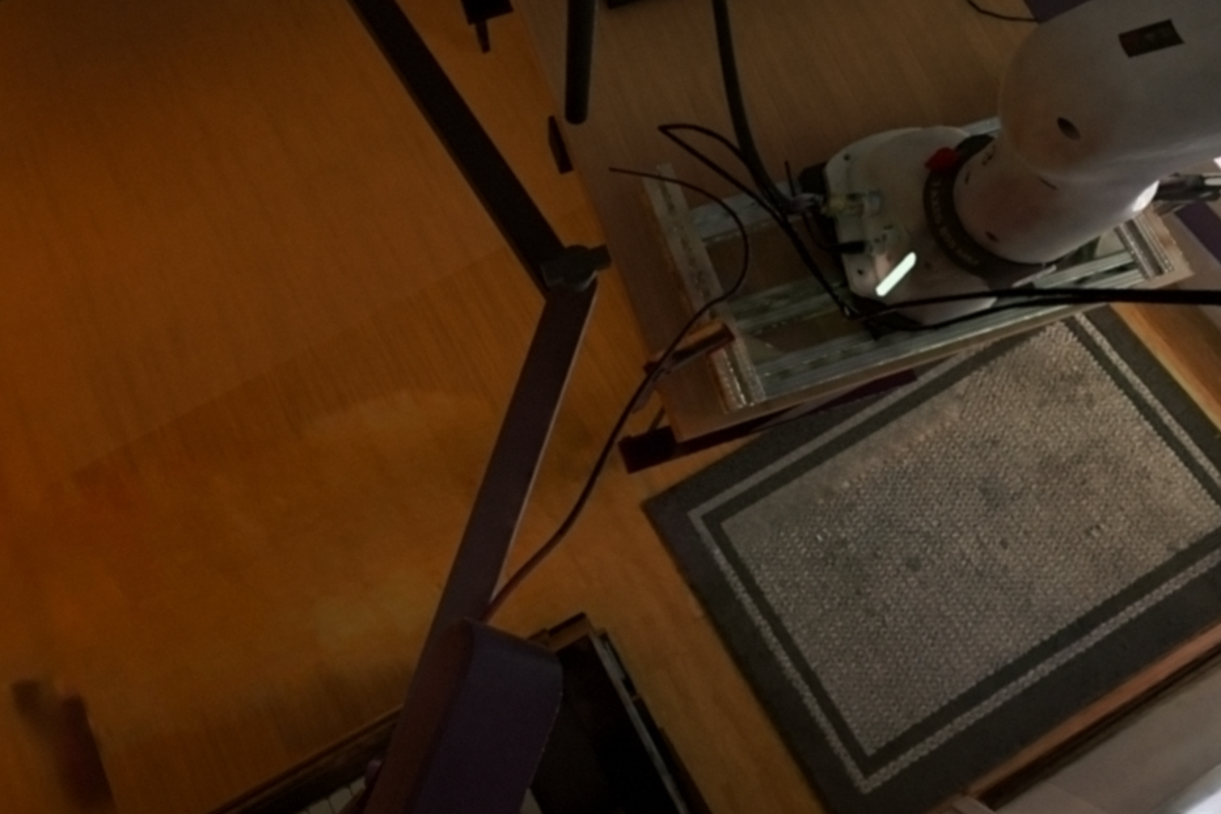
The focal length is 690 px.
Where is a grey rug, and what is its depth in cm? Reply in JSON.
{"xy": [888, 648], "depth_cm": 137.1}
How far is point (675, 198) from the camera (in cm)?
79.7
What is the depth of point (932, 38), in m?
0.874
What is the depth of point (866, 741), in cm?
133.2
